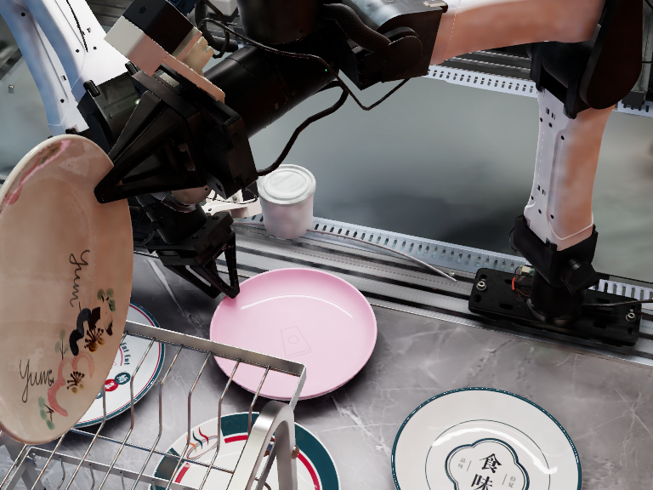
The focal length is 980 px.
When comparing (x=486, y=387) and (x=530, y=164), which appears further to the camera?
(x=530, y=164)

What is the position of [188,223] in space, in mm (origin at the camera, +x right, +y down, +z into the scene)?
(-159, -25, 1132)

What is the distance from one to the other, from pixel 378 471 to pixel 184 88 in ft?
1.73

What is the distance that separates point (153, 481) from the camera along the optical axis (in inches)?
37.57

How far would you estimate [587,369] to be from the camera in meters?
1.15

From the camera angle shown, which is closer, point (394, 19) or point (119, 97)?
point (394, 19)

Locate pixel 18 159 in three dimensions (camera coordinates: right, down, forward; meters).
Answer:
(-0.450, -0.125, 1.435)

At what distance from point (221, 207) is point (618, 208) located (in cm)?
55.1

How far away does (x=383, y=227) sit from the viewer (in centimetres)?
132.4

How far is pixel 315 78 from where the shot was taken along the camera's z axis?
2.412 feet

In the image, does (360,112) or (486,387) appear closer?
(486,387)

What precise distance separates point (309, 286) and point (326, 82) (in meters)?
0.51

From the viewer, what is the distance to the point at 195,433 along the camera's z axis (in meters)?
1.06

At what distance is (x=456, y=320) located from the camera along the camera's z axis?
1.21 meters

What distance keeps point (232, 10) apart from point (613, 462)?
100.0 centimetres

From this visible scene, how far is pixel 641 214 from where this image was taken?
4.374 feet

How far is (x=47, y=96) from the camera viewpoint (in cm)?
119.1
